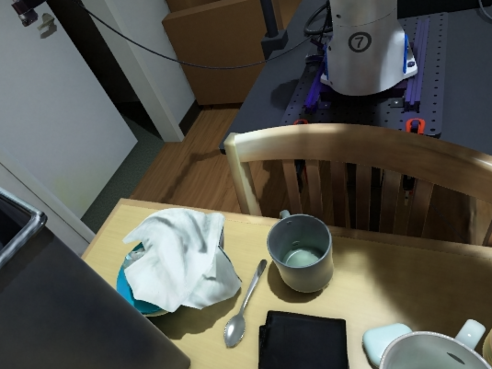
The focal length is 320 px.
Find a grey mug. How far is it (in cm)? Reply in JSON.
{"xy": [299, 244], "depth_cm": 52.6}
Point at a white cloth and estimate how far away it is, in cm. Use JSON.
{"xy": [191, 259], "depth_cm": 48.7}
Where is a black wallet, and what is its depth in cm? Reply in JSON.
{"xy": [303, 344], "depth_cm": 42.5}
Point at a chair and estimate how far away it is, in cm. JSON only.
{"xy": [304, 140], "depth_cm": 58.3}
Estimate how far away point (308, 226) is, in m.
0.488
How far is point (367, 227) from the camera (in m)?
0.642
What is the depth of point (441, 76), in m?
0.661
